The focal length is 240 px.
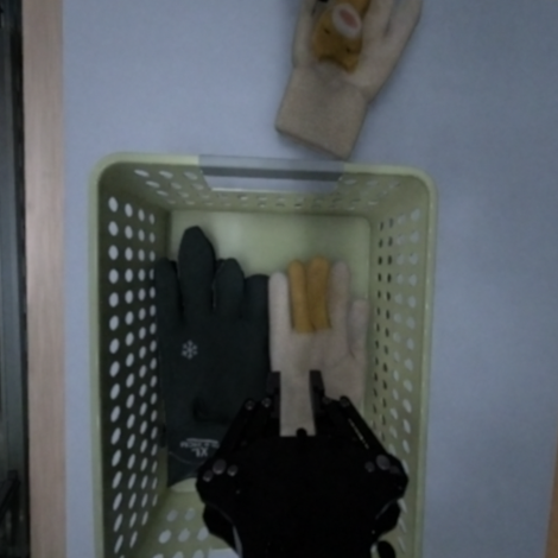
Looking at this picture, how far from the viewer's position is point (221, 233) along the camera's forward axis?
22.1 cm

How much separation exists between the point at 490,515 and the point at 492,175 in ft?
1.165

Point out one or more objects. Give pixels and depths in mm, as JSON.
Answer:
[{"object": "green plastic basket", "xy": [319, 227], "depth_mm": 225}, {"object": "beige glove", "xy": [325, 83], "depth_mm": 202}]

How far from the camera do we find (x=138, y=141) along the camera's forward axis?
216mm

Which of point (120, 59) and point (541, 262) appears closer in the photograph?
point (120, 59)

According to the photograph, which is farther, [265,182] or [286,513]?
[265,182]

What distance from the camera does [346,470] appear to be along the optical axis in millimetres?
105

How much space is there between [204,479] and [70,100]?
296 millimetres

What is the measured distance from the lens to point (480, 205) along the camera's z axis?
0.233 metres

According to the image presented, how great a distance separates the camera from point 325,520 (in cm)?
9.0

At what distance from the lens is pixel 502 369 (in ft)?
0.800

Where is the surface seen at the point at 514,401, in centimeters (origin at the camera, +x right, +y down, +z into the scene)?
(24.7, 12.8, 24.6)

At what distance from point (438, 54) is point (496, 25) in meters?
0.065

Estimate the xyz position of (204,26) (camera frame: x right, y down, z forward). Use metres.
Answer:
(-0.064, -0.218, 0.213)

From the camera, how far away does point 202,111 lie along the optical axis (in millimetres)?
217

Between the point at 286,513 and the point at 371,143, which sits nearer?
the point at 286,513

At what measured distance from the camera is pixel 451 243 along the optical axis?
23.4 centimetres
